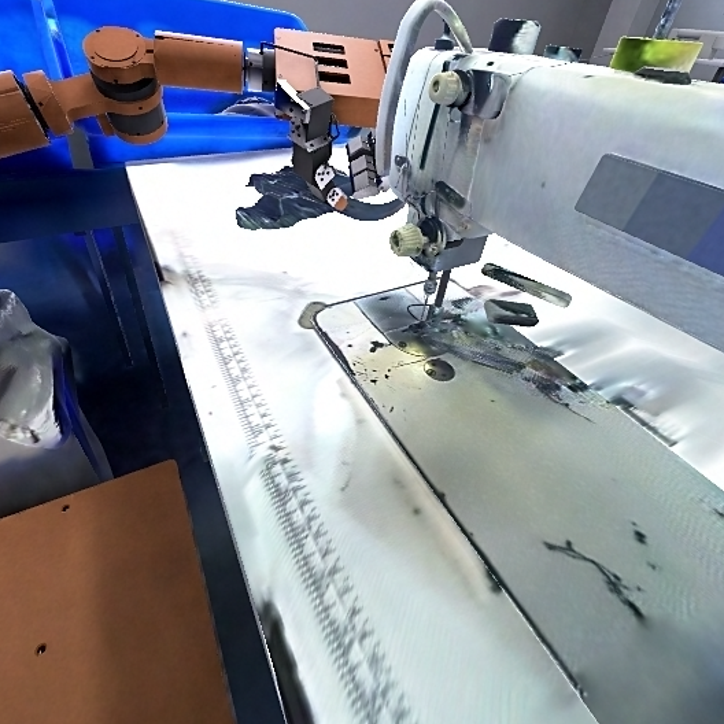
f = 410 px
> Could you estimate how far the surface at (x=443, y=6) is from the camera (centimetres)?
~19.2 centimeters
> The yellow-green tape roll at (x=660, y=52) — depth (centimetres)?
~17.1 centimeters
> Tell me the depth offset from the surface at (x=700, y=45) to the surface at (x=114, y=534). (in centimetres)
~43.6 centimeters
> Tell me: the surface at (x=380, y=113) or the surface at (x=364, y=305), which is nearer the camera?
the surface at (x=380, y=113)
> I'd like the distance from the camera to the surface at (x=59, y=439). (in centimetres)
~64.5 centimeters
